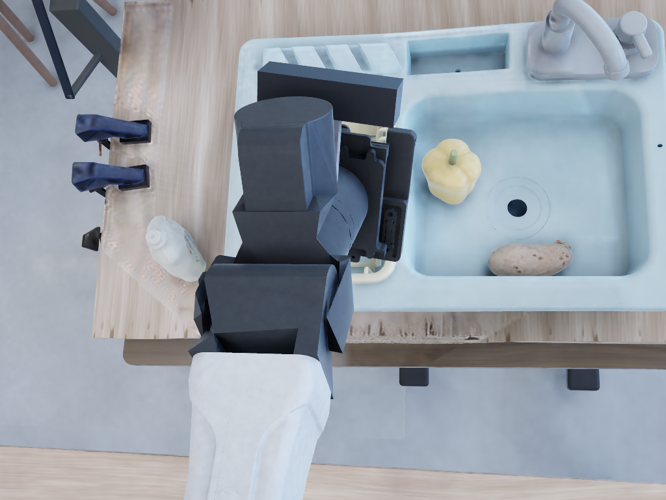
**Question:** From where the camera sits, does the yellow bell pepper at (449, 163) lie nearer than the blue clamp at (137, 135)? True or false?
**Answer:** true

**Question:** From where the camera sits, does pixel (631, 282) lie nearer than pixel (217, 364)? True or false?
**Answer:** false

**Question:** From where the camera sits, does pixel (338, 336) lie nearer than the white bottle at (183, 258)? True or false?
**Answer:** true

